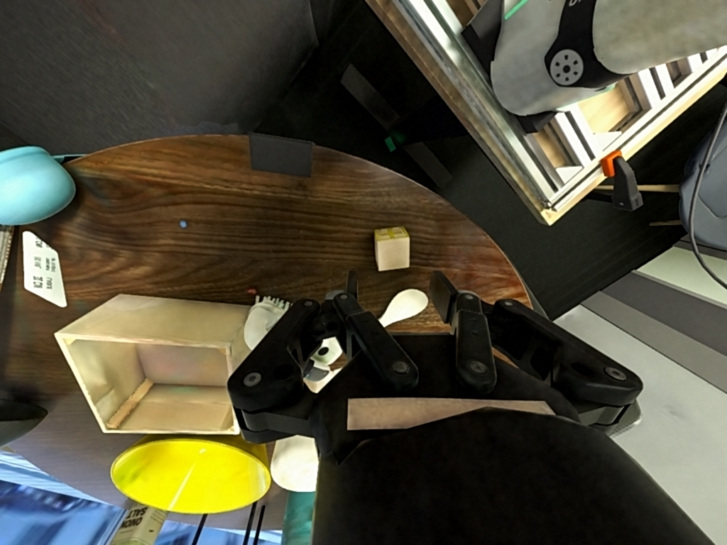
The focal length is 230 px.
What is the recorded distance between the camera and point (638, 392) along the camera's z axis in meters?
0.08

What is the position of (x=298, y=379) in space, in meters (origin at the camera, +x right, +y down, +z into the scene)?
(-0.022, 0.036, 0.078)

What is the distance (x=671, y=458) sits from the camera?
3.340 feet

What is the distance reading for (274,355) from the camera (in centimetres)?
8.6

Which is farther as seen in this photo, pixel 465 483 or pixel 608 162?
pixel 608 162

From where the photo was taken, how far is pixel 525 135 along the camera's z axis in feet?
1.31

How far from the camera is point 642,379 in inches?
48.13

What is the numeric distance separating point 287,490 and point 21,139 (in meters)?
1.20

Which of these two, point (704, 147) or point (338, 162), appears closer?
point (338, 162)

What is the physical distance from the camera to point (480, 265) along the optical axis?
26.0cm

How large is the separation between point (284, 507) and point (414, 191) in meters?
0.64

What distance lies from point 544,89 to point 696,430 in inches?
67.08

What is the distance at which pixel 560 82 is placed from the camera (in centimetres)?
27.4

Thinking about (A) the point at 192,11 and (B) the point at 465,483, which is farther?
(A) the point at 192,11

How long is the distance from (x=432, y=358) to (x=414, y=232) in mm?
167

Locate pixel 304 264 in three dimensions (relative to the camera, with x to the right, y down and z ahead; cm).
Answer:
(-6.1, -0.9, 24.2)

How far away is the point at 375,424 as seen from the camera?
62 mm
